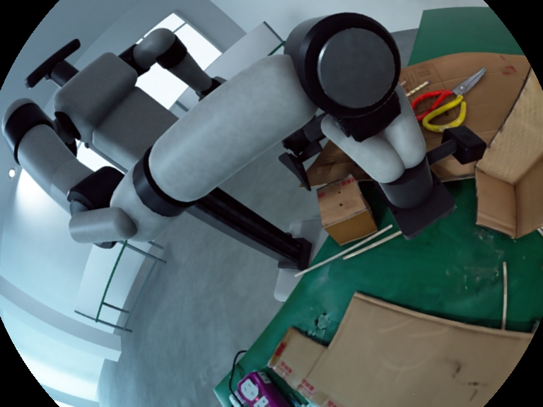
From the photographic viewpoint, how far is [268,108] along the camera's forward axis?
10.1 centimetres

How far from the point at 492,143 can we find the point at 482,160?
0.037 meters

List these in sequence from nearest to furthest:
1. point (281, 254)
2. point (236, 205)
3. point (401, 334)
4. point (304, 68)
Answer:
point (304, 68), point (401, 334), point (236, 205), point (281, 254)

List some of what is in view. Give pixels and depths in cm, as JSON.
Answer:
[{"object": "small brown cardboard box", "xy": [341, 198], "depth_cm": 29.5}, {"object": "scissors", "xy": [467, 84], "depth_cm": 20.4}]

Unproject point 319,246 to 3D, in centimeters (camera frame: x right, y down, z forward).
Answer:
(23.8, 21.3, 96.0)

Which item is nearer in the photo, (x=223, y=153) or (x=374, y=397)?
(x=223, y=153)

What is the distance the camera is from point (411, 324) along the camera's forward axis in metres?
0.184

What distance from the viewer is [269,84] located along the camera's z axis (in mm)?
95

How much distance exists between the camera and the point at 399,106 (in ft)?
0.405

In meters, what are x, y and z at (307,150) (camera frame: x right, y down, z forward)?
(0.070, -0.102, 0.379)

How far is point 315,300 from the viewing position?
0.309m

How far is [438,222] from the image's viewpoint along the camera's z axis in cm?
23.1

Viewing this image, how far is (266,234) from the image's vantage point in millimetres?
776

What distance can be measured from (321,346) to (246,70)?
342mm

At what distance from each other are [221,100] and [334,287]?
1.010ft

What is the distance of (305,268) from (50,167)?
3.157 ft

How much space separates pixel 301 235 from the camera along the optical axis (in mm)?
1074
